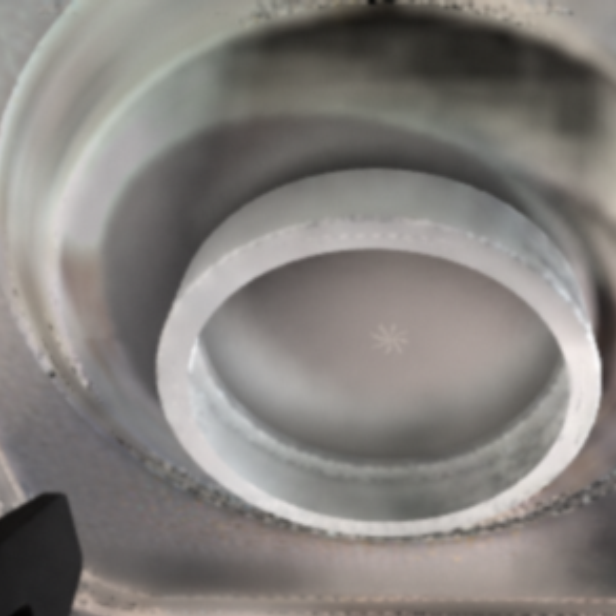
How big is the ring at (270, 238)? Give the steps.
Real size ≈ 6.8 cm
Opposite edges: (158, 352), (599, 352)
Size in pixels = 599 - 158 = 441 px
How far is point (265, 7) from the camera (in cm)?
10.6
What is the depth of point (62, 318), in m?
0.14
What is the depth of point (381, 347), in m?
0.14
